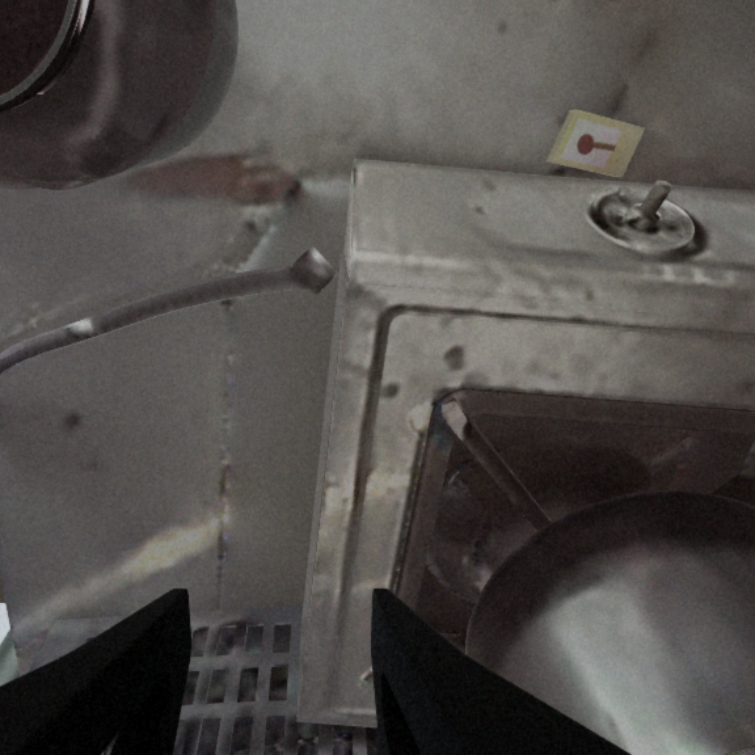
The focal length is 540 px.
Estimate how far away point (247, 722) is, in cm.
57.9
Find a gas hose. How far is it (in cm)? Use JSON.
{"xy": [197, 294], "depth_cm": 27.9}
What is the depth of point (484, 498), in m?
0.33
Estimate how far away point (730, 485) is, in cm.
26.8
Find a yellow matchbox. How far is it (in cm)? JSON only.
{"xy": [594, 142], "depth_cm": 33.7}
